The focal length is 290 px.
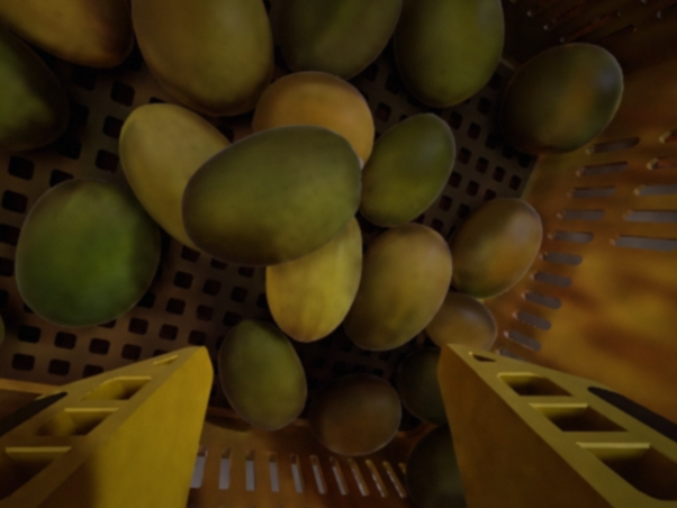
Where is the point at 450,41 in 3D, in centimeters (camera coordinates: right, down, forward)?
(5.8, -11.3, 16.8)

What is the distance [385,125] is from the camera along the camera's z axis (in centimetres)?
21.2

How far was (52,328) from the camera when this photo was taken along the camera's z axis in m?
0.161

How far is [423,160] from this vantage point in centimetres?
17.3

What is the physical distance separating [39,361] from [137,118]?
16.3cm

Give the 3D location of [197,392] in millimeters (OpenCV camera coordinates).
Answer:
(-43, 42, 79)

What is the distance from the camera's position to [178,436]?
0.067 metres

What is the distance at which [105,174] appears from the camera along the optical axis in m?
0.161

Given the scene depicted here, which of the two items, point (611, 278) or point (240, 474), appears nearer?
point (240, 474)

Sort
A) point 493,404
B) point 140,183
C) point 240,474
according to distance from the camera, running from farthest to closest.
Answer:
point 240,474, point 140,183, point 493,404

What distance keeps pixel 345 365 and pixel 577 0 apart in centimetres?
27.1

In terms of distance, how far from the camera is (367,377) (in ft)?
0.708

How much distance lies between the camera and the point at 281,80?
149 mm

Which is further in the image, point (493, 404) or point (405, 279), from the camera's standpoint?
point (405, 279)

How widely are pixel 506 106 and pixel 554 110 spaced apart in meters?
0.030

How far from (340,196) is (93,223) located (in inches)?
4.43

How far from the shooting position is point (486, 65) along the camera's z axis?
177 mm
